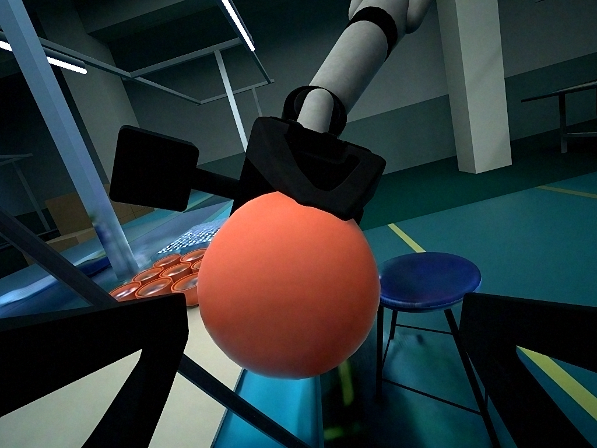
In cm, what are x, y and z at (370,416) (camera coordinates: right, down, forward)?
(24.9, 66.4, 102.7)

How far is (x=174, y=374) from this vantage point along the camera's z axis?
0.077 m

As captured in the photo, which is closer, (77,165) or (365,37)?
(365,37)

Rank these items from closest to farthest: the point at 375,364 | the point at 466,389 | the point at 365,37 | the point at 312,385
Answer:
the point at 312,385 < the point at 365,37 < the point at 466,389 < the point at 375,364

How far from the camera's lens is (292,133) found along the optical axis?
0.143 metres

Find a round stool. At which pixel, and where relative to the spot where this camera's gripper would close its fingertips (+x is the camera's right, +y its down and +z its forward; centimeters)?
[413,290], offset (34.4, 17.6, 82.2)

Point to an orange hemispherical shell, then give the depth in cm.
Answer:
(264, 315), 7.2 cm

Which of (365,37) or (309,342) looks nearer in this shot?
(309,342)

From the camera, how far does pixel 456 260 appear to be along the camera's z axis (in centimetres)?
100.2

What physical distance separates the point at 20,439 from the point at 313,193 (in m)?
0.374

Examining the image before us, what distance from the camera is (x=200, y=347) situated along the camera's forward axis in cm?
33.3

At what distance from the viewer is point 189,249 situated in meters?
0.774

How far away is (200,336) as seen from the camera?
0.355 m

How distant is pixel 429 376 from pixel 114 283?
1103 millimetres

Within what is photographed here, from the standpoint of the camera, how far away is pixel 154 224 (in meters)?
1.548

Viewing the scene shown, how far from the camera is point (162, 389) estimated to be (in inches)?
2.78

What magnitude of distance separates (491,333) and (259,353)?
0.058 meters

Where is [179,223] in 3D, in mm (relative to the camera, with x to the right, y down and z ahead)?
(-560, -4, 1396)

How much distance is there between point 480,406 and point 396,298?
365mm
